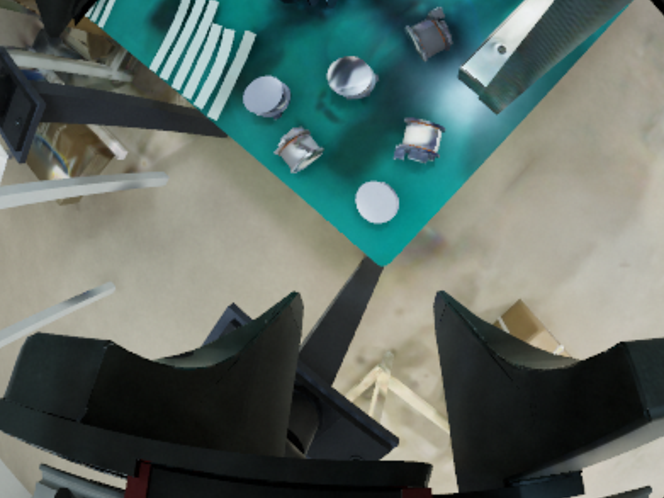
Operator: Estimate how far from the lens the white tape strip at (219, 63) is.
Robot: 31.6 cm
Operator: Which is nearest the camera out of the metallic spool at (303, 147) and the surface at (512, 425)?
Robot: the surface at (512, 425)
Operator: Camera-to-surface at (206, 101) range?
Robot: 32.7 cm
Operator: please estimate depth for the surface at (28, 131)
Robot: 39.4 cm
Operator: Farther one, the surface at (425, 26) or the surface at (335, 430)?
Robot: the surface at (335, 430)
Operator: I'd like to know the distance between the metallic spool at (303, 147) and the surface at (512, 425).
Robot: 26.0 cm
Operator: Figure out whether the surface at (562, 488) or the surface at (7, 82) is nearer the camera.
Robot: the surface at (562, 488)
